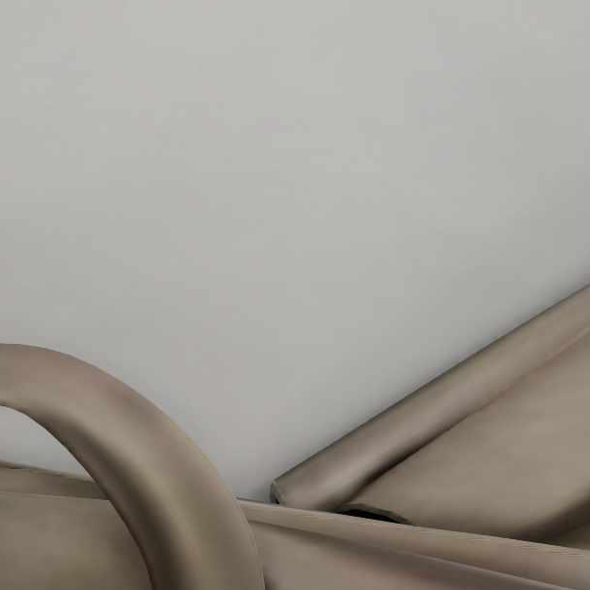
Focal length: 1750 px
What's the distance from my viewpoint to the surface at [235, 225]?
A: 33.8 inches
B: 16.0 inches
B
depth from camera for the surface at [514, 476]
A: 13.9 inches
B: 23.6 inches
A
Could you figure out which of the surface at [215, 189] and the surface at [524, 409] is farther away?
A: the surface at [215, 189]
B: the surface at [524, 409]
A
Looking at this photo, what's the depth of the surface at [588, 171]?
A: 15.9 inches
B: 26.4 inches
A
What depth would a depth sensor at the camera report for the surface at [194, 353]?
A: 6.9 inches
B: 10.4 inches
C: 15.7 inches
C
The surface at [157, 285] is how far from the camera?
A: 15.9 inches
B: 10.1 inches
A
